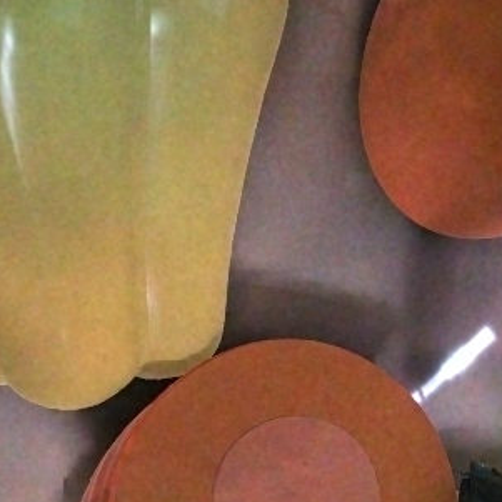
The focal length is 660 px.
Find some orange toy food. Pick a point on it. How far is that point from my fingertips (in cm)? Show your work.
Where the fingertips would meet: pixel (223, 490), depth ≈ 7.5 cm
Orange toy food: pixel (327, 487), depth ≈ 6.9 cm
Ahead = object depth - fingertip depth = 6.9 - 7.5 = -0.6 cm
Right of the fingertips ≈ 1.1 cm
Down from the fingertips ≈ -0.2 cm
Distance = √(ahead² + right² + down²) = √((-0.6)² + 1.1² + (-0.2)²) = 1.3 cm
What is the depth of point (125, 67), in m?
0.053
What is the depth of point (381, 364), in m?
0.087
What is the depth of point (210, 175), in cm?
6.3
